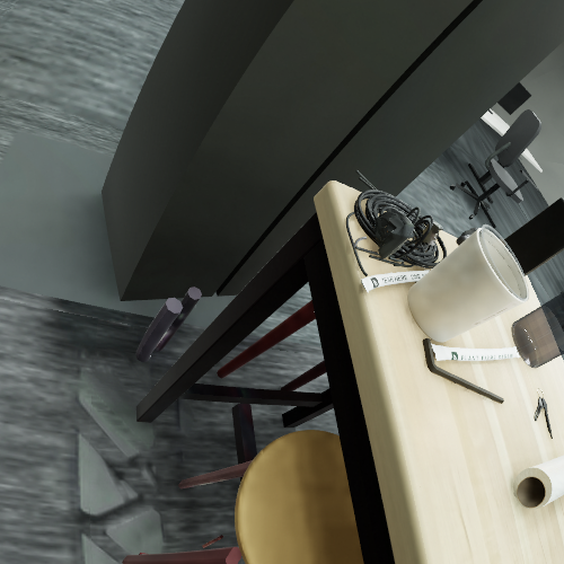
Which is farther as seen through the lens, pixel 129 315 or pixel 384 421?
pixel 129 315

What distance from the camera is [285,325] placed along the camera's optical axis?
1.136 meters

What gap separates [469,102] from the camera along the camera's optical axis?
1.066m

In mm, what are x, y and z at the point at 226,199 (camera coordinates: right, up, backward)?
(-149, 220, -1113)

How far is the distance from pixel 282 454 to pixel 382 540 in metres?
0.326

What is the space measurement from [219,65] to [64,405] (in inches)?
38.64

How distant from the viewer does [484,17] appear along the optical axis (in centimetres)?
78.4

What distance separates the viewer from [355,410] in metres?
0.452

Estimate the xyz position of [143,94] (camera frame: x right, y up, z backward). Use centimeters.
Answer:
(-44.0, 59.4, -121.4)

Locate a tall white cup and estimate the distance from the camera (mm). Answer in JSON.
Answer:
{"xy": [461, 278], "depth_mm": 425}

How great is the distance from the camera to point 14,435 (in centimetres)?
94.8

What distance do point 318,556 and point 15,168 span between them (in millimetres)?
1614

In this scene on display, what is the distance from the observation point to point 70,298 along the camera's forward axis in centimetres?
126.9

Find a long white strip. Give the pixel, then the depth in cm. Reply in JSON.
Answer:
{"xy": [450, 352], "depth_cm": 47.9}

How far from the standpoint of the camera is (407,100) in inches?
39.11

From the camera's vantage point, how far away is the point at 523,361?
615 mm

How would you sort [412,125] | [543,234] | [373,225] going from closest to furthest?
1. [373,225]
2. [543,234]
3. [412,125]

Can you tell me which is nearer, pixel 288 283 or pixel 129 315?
pixel 288 283

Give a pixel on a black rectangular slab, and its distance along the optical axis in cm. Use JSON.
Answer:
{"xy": [563, 231], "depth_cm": 59.8}

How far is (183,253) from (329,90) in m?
0.649

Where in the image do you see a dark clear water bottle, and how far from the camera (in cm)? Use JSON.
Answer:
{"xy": [560, 327], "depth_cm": 55.7}
